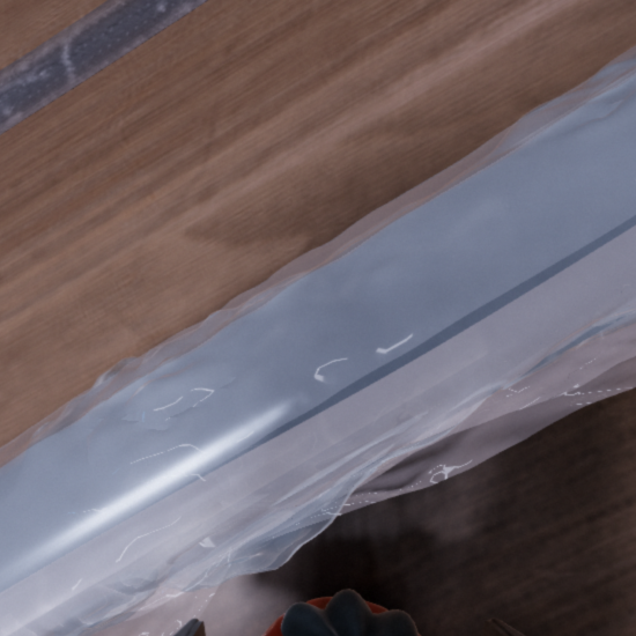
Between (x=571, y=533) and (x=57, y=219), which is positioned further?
(x=57, y=219)

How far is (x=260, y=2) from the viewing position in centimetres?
14.0

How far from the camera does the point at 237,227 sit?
13.1 cm

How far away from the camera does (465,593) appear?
0.366 ft

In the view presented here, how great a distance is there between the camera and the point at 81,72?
146 millimetres

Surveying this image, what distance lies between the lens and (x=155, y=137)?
0.14 meters

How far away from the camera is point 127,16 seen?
146 mm

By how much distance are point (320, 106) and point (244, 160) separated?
2.8 cm

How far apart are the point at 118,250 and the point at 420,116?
10.1cm

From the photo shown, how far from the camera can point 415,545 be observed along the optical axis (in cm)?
11.4

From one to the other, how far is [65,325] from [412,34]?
14.0cm

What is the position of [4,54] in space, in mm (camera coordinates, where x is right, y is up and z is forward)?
(-114, 96, 152)

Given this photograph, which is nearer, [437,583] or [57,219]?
[437,583]

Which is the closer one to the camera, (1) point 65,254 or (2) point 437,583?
(2) point 437,583

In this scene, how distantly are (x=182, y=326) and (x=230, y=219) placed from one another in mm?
36

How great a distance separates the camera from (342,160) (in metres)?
0.13

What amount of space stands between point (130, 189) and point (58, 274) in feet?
0.12

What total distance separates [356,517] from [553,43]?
0.468 ft

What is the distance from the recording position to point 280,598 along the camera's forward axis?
11.7cm

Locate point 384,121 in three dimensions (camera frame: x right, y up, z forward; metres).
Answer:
(0.020, 0.058, 0.129)

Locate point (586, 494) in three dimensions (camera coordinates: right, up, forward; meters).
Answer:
(0.065, -0.042, 0.111)
